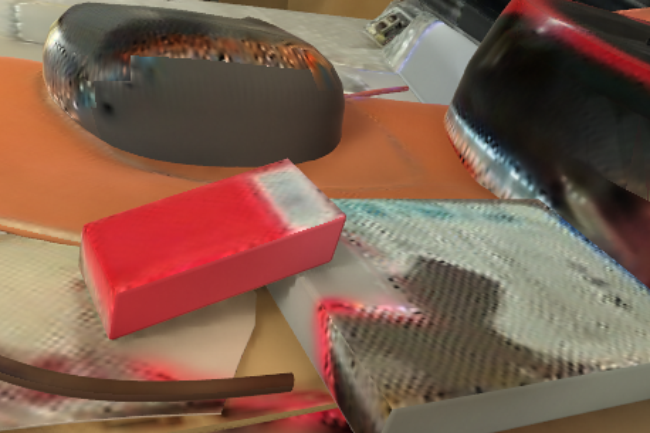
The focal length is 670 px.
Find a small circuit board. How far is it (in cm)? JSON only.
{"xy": [399, 20], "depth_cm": 64.7}
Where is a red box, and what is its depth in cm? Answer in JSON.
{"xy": [131, 269], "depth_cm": 11.4}
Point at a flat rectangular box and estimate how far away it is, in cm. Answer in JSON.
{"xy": [425, 352], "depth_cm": 11.0}
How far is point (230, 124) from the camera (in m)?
0.193
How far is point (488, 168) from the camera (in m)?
0.224
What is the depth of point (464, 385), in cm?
10.4
